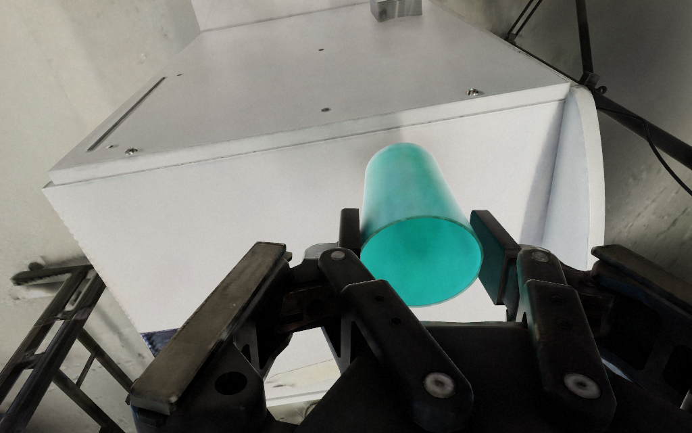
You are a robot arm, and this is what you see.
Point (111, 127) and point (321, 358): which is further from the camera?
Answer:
point (321, 358)
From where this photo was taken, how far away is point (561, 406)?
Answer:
around 7.1 centimetres
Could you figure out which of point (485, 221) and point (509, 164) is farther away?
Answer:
point (509, 164)
